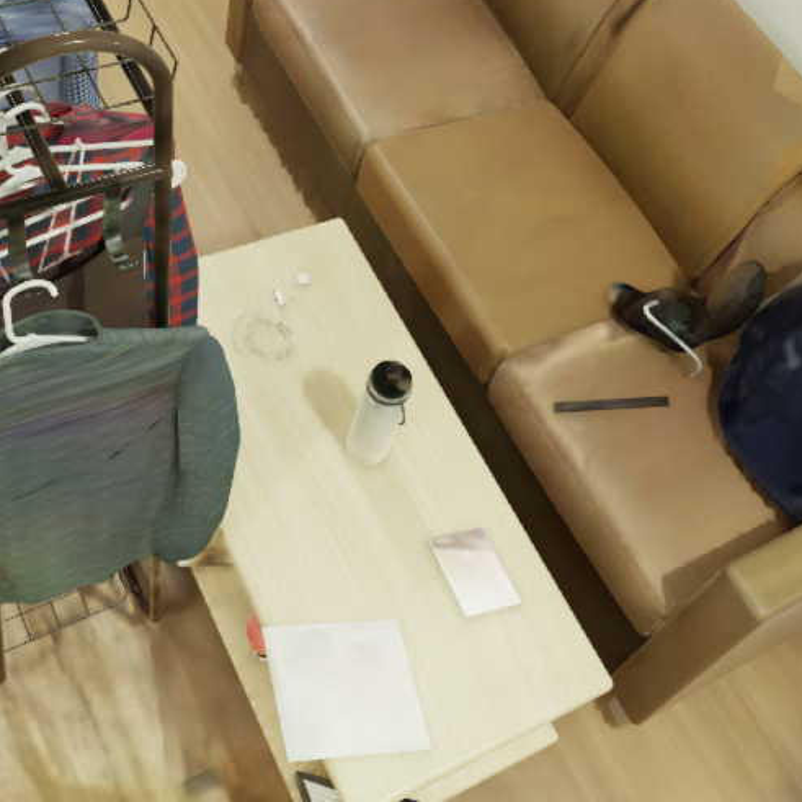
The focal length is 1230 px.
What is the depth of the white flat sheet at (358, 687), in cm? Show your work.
Actual span ≈ 22.7 cm
Edges: (274, 695), (414, 682)
Span in pixels = √((414 − 274)² + (695 − 682)²) = 141 px
Depth = focal length × actual span ÷ span in pixels = 1230 × 22.7 ÷ 141 = 198.0 cm
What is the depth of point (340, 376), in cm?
230.3
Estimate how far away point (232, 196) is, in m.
3.085
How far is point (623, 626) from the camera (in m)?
2.323
